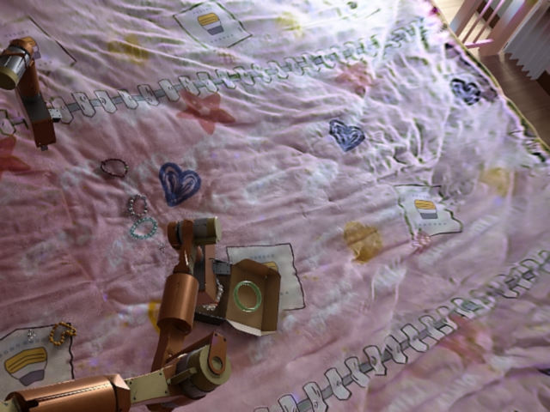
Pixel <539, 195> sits 193 cm from the camera.
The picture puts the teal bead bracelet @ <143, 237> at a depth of 147 cm.
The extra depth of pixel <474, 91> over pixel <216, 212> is 57 cm.
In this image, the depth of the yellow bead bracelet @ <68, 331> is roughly 129 cm.
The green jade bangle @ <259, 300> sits 145 cm from the camera.
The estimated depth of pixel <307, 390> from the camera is 137 cm.
